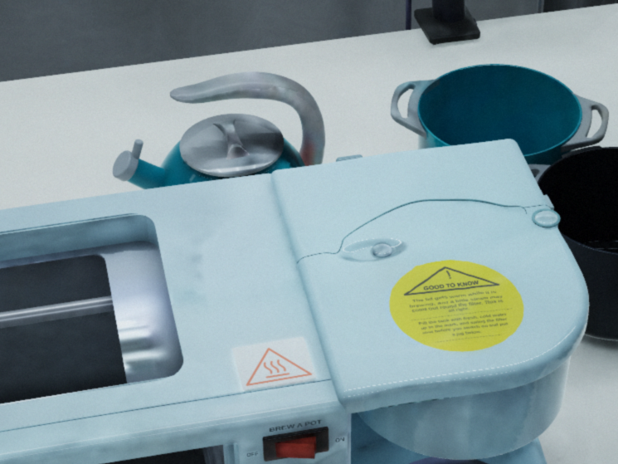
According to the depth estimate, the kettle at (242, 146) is 1161 millimetres from the camera.
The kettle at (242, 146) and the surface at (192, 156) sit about 34 millimetres from each other.
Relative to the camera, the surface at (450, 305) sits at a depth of 845 millimetres.
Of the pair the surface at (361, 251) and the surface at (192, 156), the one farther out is the surface at (192, 156).
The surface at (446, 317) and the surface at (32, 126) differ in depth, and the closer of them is the surface at (446, 317).
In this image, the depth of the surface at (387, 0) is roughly 1936 millimetres.
